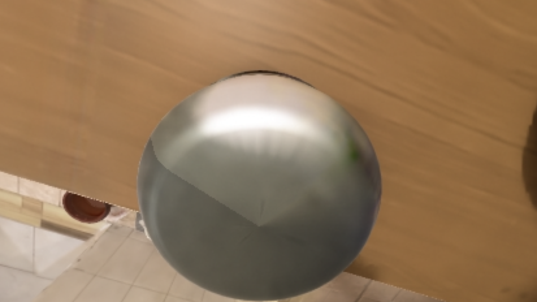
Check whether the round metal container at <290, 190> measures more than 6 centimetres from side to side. yes
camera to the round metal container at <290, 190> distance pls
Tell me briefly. That's 7.4 centimetres.
